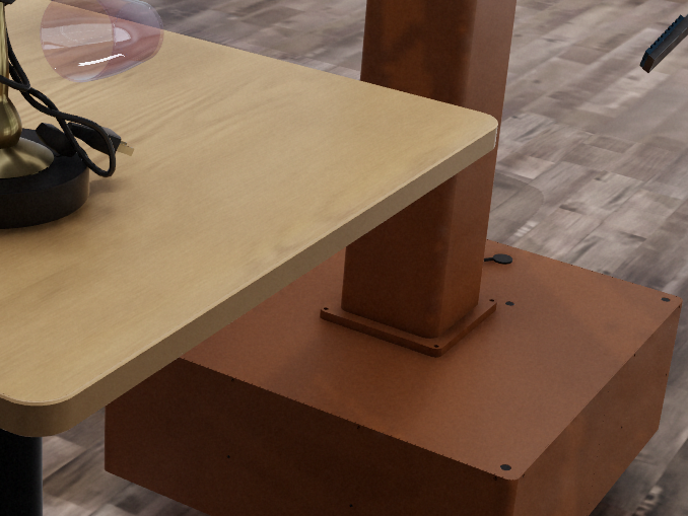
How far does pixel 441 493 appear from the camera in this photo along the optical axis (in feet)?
5.521

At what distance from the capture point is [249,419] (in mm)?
1794

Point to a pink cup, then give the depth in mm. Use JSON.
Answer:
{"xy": [113, 23], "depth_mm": 1257}

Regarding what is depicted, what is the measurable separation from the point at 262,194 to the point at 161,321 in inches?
8.47

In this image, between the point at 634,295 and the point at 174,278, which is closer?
the point at 174,278

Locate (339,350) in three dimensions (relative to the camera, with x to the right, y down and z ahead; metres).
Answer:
(-0.006, 0.113, 1.865)

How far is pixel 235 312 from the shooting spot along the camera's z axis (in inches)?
38.34

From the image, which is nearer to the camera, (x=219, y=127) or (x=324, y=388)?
(x=219, y=127)

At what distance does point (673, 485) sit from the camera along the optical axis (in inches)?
84.28

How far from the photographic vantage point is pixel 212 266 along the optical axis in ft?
3.263

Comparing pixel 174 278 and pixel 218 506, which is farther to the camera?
pixel 218 506

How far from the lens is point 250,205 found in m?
1.090

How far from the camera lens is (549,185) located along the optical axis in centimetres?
314.0

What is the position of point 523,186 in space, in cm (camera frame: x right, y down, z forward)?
(36.9, -14.8, 312.3)

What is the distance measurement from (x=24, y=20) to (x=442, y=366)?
0.684 metres

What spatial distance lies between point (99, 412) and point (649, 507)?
792mm

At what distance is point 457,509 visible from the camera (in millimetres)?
1680

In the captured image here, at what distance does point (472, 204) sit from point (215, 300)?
95.0 cm
